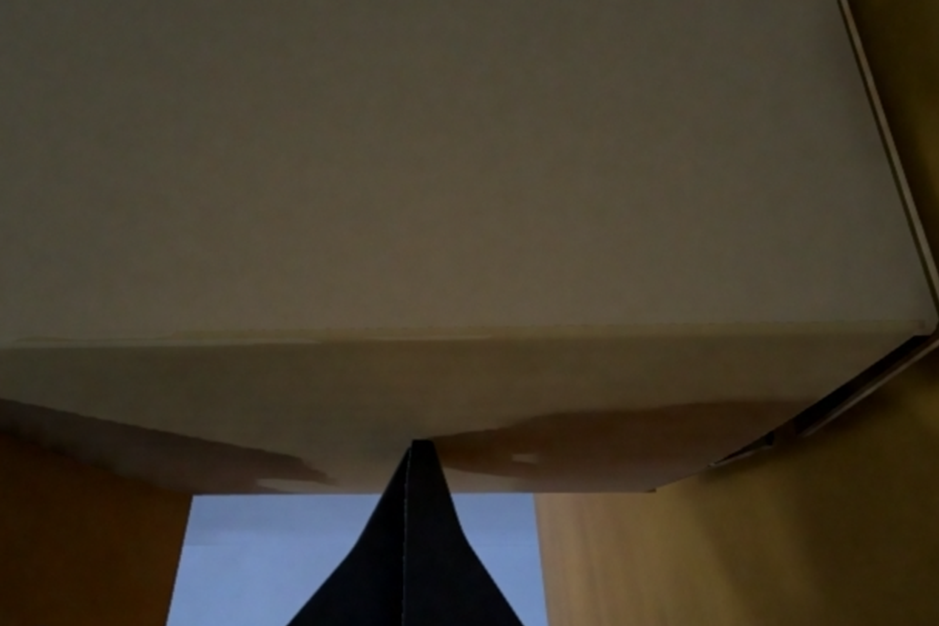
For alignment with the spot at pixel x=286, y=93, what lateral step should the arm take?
0.017 meters to the left
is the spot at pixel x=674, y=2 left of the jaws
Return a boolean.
false
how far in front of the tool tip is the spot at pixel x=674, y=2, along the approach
0.027 meters
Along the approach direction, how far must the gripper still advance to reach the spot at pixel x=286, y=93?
0.012 meters
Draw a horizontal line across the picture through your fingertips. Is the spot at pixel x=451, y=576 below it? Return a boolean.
true
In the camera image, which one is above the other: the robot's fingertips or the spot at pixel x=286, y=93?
the spot at pixel x=286, y=93
